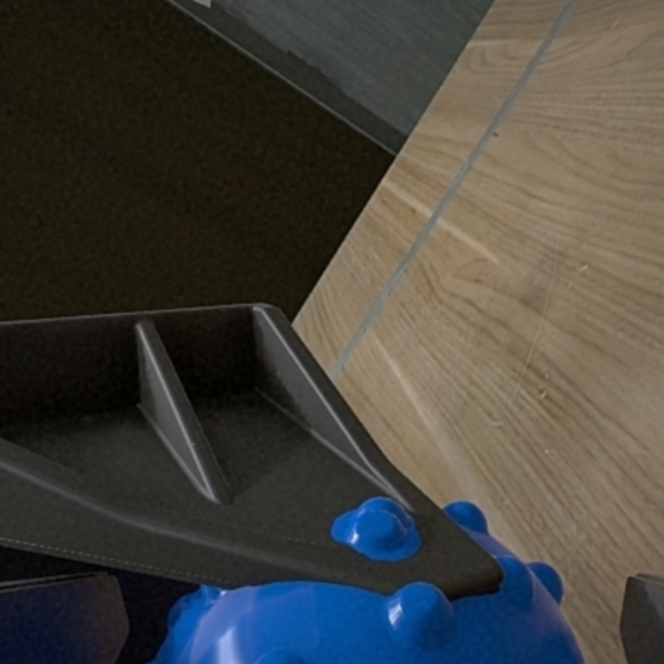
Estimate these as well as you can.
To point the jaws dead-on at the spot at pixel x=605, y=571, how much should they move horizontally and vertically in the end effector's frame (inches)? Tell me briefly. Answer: Move 2.9 in to the right and 4.7 in down.
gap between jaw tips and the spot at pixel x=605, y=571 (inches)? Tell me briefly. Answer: Estimated at 7.4 in.
